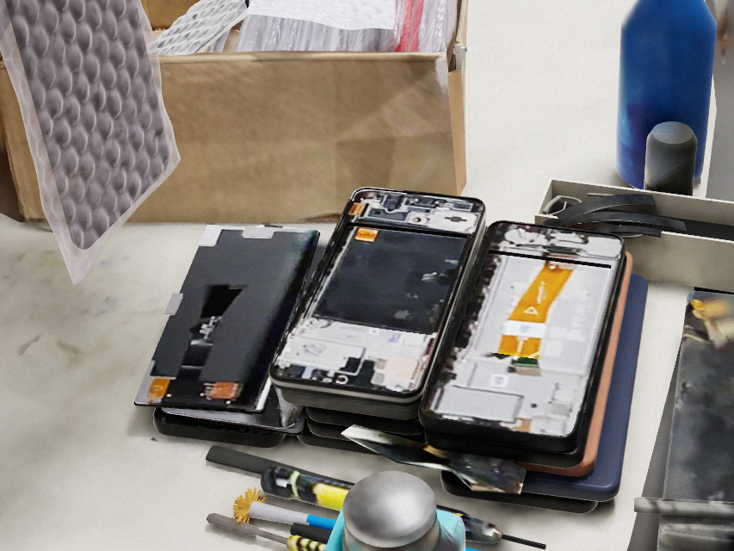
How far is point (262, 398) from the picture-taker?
0.685 m

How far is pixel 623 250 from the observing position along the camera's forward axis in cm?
71.4

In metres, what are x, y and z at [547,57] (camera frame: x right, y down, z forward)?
(0.122, -0.147, 0.951)

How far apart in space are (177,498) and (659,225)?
29.8 cm

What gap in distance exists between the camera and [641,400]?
692 millimetres

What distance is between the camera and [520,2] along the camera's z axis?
1013mm

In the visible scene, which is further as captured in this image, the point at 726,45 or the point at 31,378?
the point at 726,45

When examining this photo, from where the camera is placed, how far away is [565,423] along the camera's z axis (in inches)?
24.54

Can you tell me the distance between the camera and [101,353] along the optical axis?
749mm

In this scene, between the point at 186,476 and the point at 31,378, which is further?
the point at 31,378

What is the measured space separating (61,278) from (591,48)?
39.2 centimetres

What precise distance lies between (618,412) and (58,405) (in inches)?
11.09

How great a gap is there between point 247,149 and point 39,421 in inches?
7.85

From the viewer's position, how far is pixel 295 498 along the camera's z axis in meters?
0.651

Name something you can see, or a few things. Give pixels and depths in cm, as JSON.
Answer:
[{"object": "precision screwdriver", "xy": [275, 483], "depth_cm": 65.1}, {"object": "black phone screen", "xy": [231, 336], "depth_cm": 72.2}, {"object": "dark vial", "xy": [667, 161], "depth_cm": 76.0}, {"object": "bubble wrap pouch", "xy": [92, 166], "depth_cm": 58.2}, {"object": "phone cover", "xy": [286, 412], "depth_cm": 68.1}, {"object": "phone assembly", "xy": [373, 336], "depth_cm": 67.9}]

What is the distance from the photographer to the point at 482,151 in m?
0.870

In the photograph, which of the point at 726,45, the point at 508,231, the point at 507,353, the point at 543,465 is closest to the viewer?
the point at 543,465

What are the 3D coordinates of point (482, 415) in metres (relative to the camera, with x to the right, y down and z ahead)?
(0.052, 0.063, 0.631)
